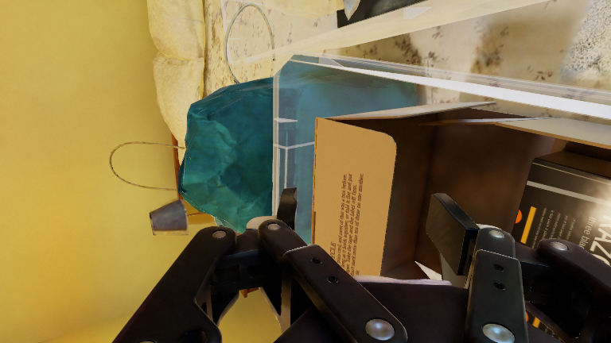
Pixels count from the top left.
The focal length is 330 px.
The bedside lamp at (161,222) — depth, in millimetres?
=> 1895
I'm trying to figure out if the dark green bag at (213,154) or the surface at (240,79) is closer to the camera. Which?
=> dark green bag at (213,154)
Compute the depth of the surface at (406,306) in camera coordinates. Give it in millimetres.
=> 87
